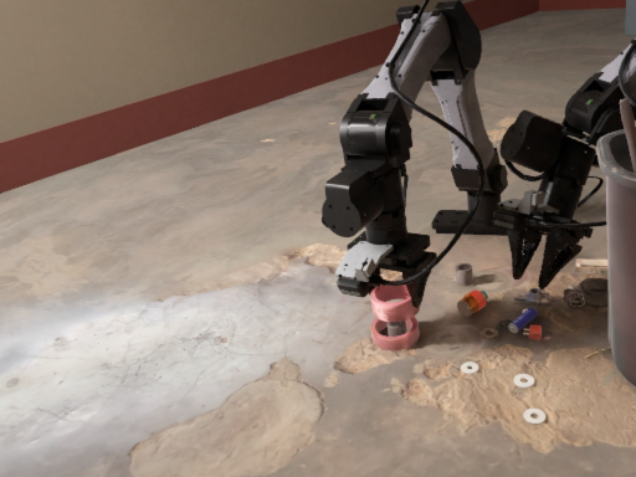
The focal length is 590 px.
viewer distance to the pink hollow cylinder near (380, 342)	0.87m
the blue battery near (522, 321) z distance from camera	0.85m
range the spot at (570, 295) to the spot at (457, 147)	0.31m
